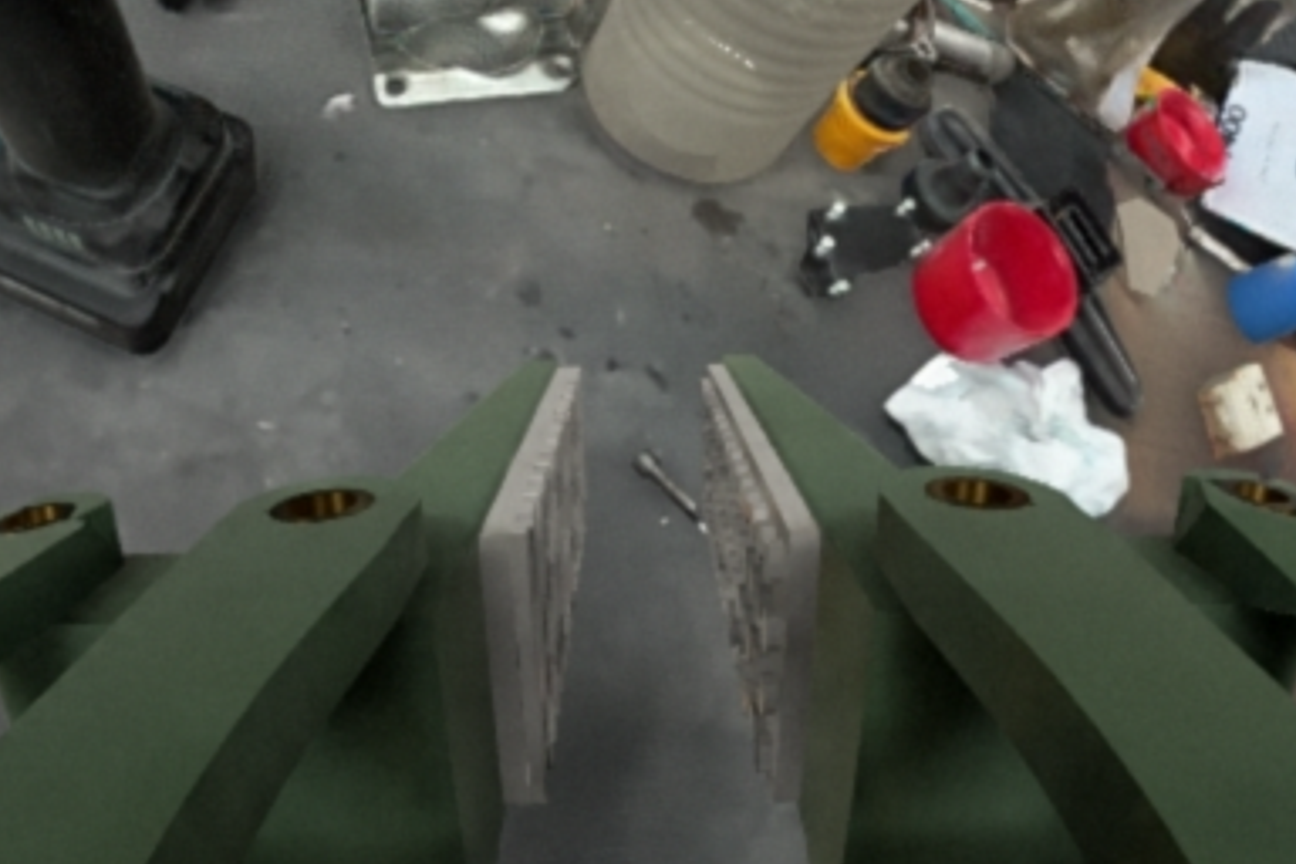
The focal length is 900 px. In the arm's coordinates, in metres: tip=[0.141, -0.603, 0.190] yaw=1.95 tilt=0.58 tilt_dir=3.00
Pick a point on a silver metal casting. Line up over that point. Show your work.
Silver metal casting: at (474, 8)
Where the gripper would land: (487, 565)
Error right in the image ≈ -0.012 m
Error up in the image ≈ 0.179 m
Image right, in the arm's axes = (cos(yaw), sin(yaw)) = (cos(1.95), sin(1.95)) = (-0.370, 0.929)
Image up, in the arm's axes = (-sin(yaw), cos(yaw)) = (-0.929, -0.370)
Move = error right × image right + error up × image up = -0.012 × (-0.370, 0.929) + 0.179 × (-0.929, -0.370) = (-0.162, -0.077) m
New position = tip + move = (0.141, -0.603) + (-0.162, -0.077) = (-0.021, -0.680) m
Length of the move = √((-0.162)² + (-0.077)²) = 0.179 m
Lined up before the move (within 0.02 m)? 0.179 ≥ 0.02, so no
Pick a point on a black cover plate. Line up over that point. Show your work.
Black cover plate: at (875, 237)
Where the gripper would land: (487, 565)
Error right in the image ≈ 0.141 m
Error up in the image ≈ 0.124 m
Image right, in the arm's axes = (cos(yaw), sin(yaw)) = (cos(1.95), sin(1.95)) = (-0.370, 0.929)
Image up, in the arm's axes = (-sin(yaw), cos(yaw)) = (-0.929, -0.370)
Move = error right × image right + error up × image up = 0.141 × (-0.370, 0.929) + 0.124 × (-0.929, -0.370) = (-0.167, 0.085) m
New position = tip + move = (0.141, -0.603) + (-0.167, 0.085) = (-0.026, -0.518) m
Length of the move = √((-0.167)² + 0.085²) = 0.187 m
Lined up before the move (within 0.02 m)? 0.187 ≥ 0.02, so no
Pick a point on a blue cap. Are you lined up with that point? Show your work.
Blue cap: at (1260, 312)
Where the gripper would land: (487, 565)
Error right in the image ≈ 0.381 m
Error up in the image ≈ 0.135 m
Image right, in the arm's axes = (cos(yaw), sin(yaw)) = (cos(1.95), sin(1.95)) = (-0.370, 0.929)
Image up, in the arm's axes = (-sin(yaw), cos(yaw)) = (-0.929, -0.370)
Move = error right × image right + error up × image up = 0.381 × (-0.370, 0.929) + 0.135 × (-0.929, -0.370) = (-0.266, 0.304) m
New position = tip + move = (0.141, -0.603) + (-0.266, 0.304) = (-0.125, -0.299) m
Length of the move = √((-0.266)² + 0.304²) = 0.404 m
Lined up (within 0.02 m)? 0.404 ≥ 0.02, so no
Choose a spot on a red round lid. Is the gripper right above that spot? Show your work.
Red round lid: at (1159, 146)
Where the gripper would land: (487, 565)
Error right in the image ≈ 0.317 m
Error up in the image ≈ 0.210 m
Image right, in the arm's axes = (cos(yaw), sin(yaw)) = (cos(1.95), sin(1.95)) = (-0.370, 0.929)
Image up, in the arm's axes = (-sin(yaw), cos(yaw)) = (-0.929, -0.370)
Move = error right × image right + error up × image up = 0.317 × (-0.370, 0.929) + 0.210 × (-0.929, -0.370) = (-0.312, 0.217) m
New position = tip + move = (0.141, -0.603) + (-0.312, 0.217) = (-0.171, -0.386) m
Length of the move = √((-0.312)² + 0.217²) = 0.380 m
Lined up (within 0.02 m)? 0.380 ≥ 0.02, so no
